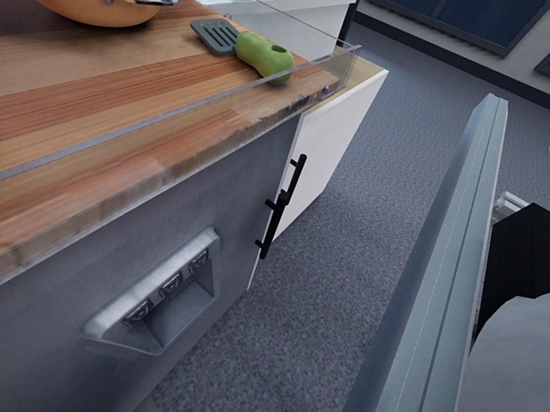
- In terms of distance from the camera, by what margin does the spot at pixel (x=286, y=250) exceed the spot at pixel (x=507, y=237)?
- about 26.2 inches
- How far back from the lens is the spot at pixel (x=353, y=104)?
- about 19.1 inches
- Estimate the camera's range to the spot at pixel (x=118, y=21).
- about 5.8 inches
